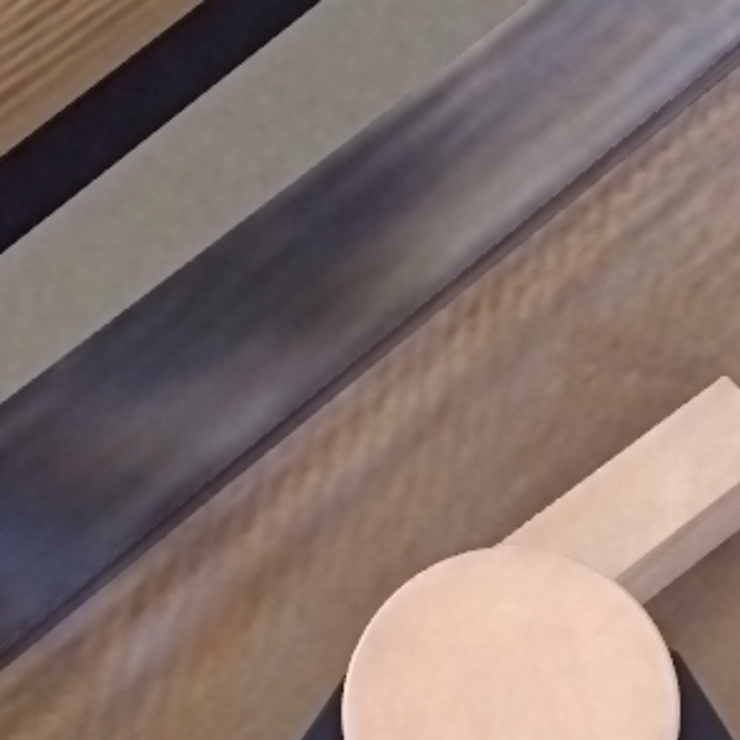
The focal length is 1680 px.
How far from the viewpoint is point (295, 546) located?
0.28 metres

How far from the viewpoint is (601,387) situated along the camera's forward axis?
0.956 feet

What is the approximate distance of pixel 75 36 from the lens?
6.71 inches

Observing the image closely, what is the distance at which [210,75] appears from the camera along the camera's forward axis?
0.18 m

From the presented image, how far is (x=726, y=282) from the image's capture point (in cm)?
29.8

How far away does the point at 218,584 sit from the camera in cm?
28.2

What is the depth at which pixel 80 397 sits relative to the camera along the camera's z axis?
0.29 meters

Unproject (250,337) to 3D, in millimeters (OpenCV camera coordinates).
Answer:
(-20, -5, 296)

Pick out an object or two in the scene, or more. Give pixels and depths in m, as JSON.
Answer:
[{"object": "wooden block", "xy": [624, 507], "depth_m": 0.250}]

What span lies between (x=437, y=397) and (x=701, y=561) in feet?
0.18

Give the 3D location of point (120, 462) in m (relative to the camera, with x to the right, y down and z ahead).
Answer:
(-0.042, 0.016, 0.288)

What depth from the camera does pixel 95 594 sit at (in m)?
0.28
